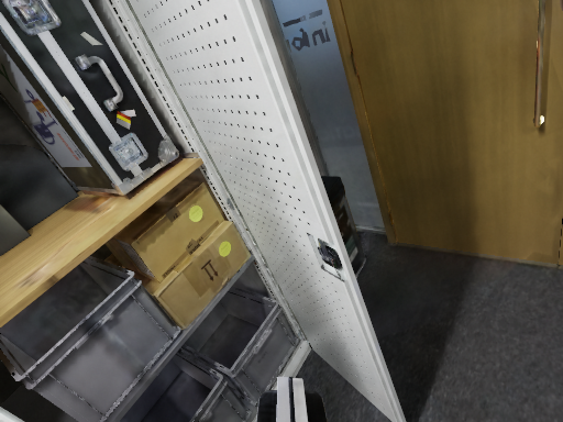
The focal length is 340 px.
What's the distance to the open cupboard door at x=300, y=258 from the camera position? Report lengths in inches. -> 42.8 inches.
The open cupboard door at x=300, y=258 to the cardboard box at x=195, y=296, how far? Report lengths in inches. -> 19.0 inches.
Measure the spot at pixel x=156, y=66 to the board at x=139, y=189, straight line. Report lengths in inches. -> 16.3 inches.
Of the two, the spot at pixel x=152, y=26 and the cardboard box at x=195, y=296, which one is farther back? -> The cardboard box at x=195, y=296.
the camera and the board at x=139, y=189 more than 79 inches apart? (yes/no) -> No.
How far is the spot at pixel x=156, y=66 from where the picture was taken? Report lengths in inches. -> 43.2 inches.
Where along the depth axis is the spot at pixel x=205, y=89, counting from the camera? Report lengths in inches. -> 34.9 inches.
